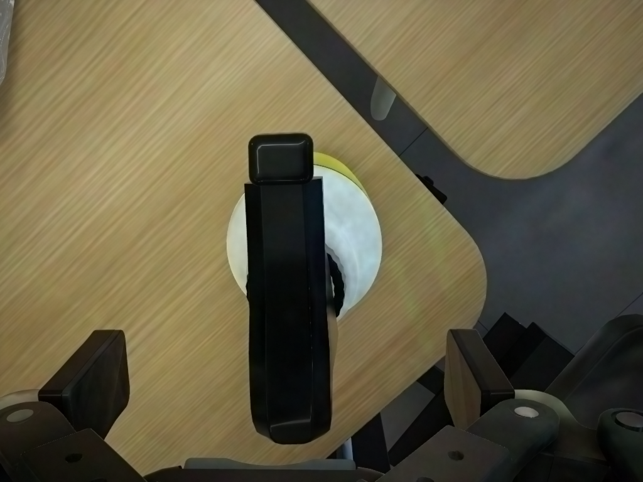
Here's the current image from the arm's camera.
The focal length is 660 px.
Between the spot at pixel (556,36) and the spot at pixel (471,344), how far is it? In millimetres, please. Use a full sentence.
The segment joining the spot at pixel (471,344) and the spot at pixel (556,36) has a length of 285 mm.
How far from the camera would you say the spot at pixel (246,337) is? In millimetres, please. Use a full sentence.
The distance between the lens and the spot at pixel (246,337) is 417 mm.
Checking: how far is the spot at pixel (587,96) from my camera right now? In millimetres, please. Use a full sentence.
Relative to the camera, the spot at pixel (587,96) sits at a depth of 390 mm.
